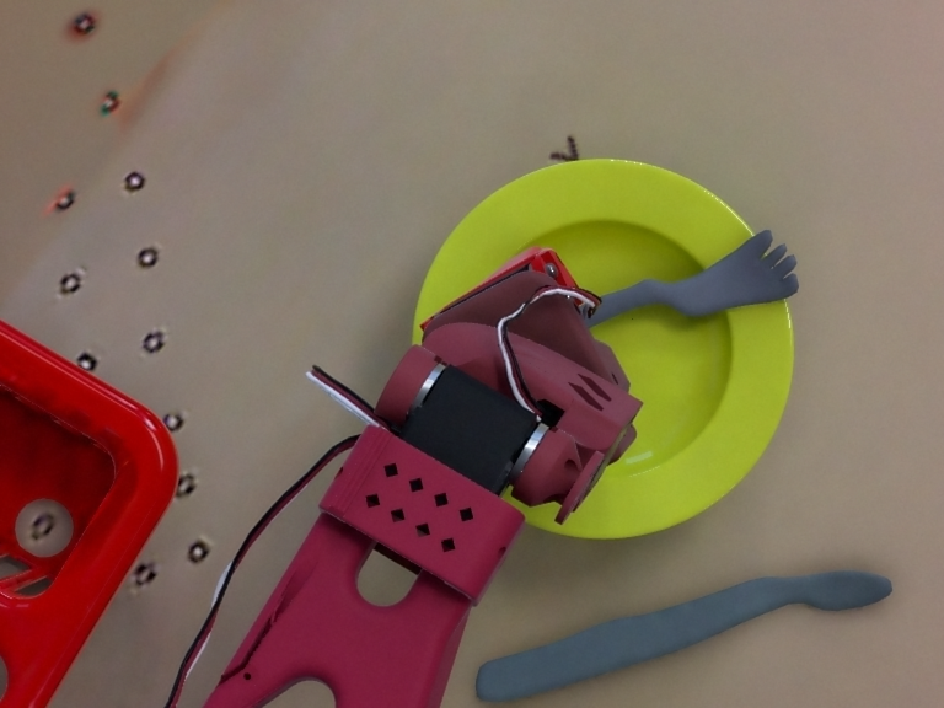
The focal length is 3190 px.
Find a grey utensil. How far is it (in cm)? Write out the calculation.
Pixel: (591, 656)
Opposite edges: (475, 681), (877, 574)
Apparent span = sqrt((877 - 475)^2 + (681 - 574)^2) = 416 px
Actual span ≈ 14.5 cm
Depth = focal length * actual span / apparent span = 3190 * 14.5 / 416 = 111.2 cm
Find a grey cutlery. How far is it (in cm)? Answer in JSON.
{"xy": [735, 272], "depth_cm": 106.5}
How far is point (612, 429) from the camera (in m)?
0.929
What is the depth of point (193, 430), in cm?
113.3
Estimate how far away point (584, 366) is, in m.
0.971
